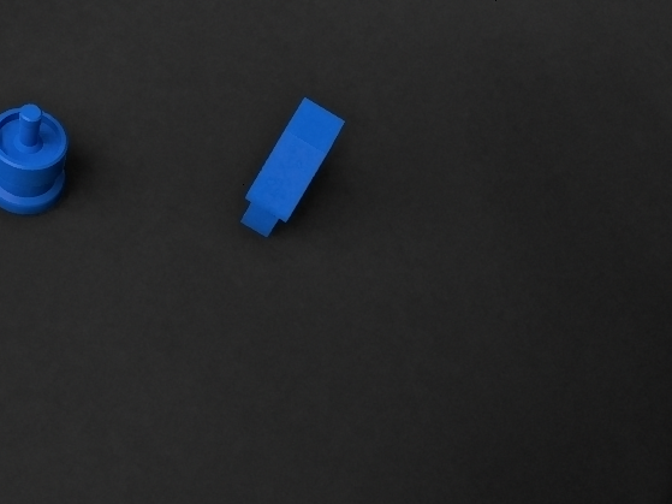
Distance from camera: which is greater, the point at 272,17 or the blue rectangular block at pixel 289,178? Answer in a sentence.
The point at 272,17 is deeper.
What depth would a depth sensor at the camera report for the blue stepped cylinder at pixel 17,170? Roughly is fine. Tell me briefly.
13 cm.
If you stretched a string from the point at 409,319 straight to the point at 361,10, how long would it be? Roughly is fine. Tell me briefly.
Best guess: 9 cm.
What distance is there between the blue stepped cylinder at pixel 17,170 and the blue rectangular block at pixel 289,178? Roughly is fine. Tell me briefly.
Close to 5 cm.
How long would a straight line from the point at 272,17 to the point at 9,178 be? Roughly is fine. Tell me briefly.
Somewhere around 9 cm.
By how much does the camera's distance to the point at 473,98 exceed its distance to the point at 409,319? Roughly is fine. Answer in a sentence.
I'd say 4 cm.
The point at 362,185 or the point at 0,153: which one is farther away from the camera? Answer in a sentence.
I think the point at 362,185.
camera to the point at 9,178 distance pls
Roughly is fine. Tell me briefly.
About 13 cm.
